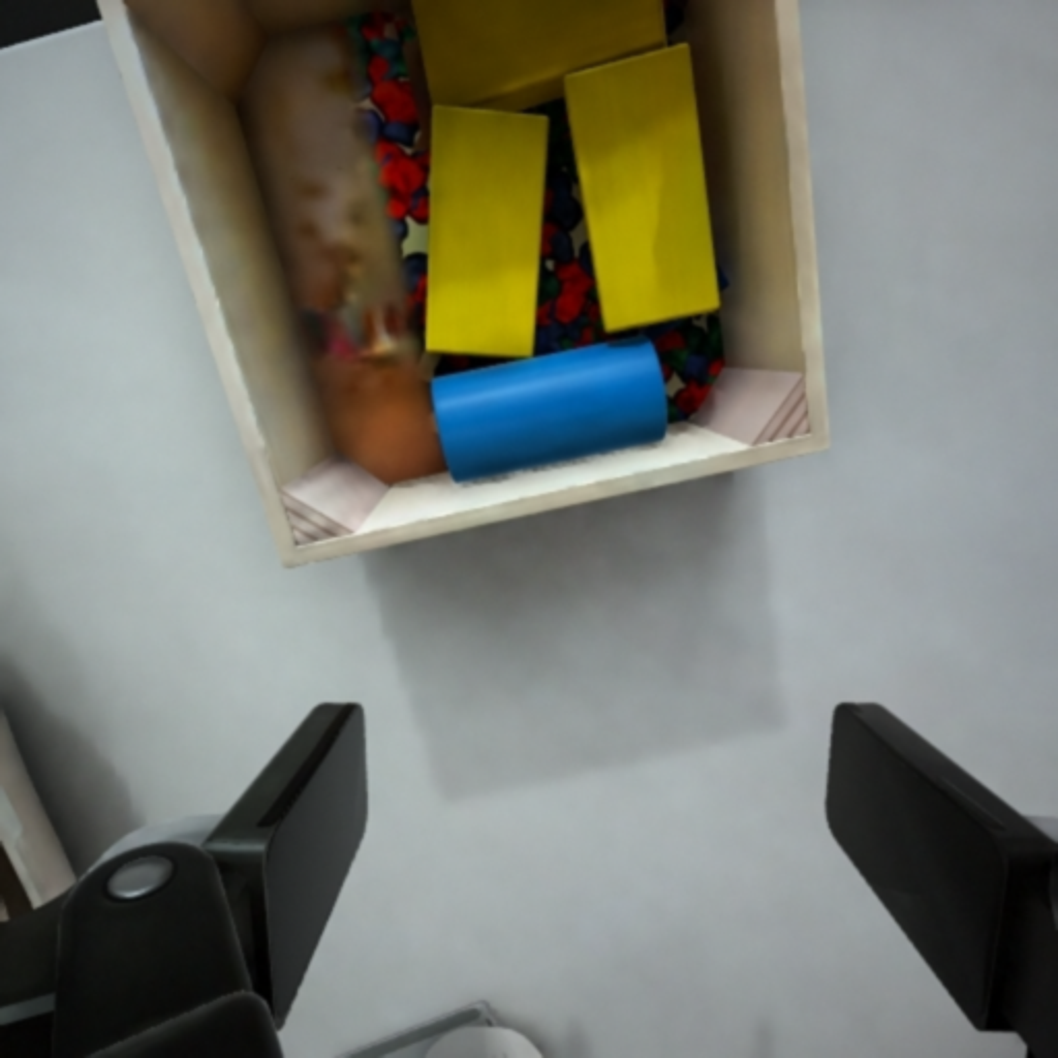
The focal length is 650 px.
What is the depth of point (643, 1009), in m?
0.277
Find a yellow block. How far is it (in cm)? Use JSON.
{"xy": [649, 189], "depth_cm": 15.9}
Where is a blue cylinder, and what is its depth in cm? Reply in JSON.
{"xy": [625, 375], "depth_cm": 16.8}
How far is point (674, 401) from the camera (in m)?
0.199
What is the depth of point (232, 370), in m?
0.140
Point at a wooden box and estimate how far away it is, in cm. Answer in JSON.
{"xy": [158, 42], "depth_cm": 13.4}
